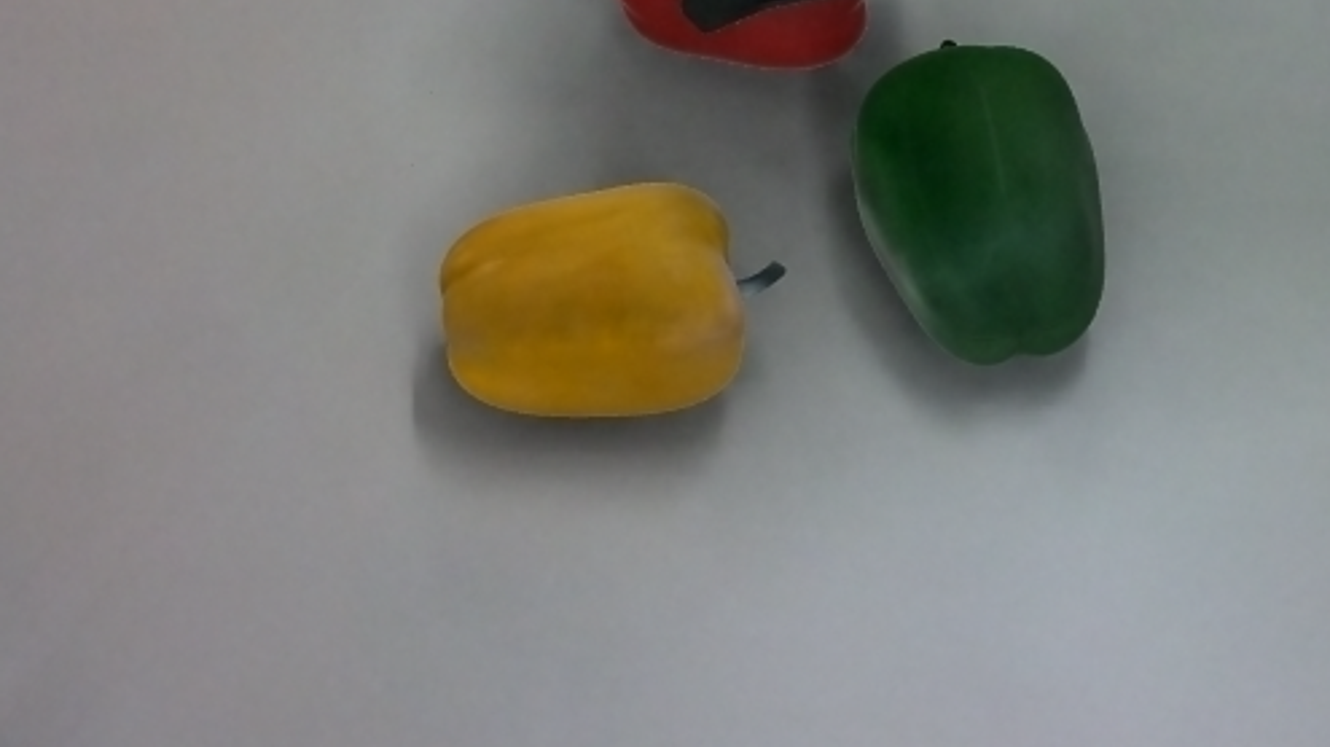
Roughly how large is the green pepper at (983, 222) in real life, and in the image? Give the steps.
Real span ≈ 10.1 cm
Edge pixels: (953, 40), (1006, 362)
Span in pixels = √((1006 − 953)² + (362 − 40)²) = 326 px
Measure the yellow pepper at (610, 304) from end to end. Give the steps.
Real span ≈ 10.5 cm
Edge pixels: (443, 332), (784, 275)
Span in pixels = √((784 − 443)² + (332 − 275)²) = 346 px
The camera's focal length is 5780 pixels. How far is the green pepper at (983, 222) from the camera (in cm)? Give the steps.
Distance from the camera = focal length × real span ÷ span in pixels = 5780 × 10.1 ÷ 326 = 179.1 cm
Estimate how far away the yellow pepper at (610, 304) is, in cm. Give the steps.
Distance from the camera = focal length × real span ÷ span in pixels = 5780 × 10.5 ÷ 346 = 175.4 cm
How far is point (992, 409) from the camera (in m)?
1.779
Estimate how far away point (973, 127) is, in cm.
176.0
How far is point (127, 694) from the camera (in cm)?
169.2
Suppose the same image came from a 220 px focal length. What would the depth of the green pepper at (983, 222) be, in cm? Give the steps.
Distance from the camera = focal length × real span ÷ span in pixels = 220 × 10.1 ÷ 326 = 6.8 cm
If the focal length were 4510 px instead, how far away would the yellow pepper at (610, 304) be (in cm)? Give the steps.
Distance from the camera = focal length × real span ÷ span in pixels = 4510 × 10.5 ÷ 346 = 136.9 cm
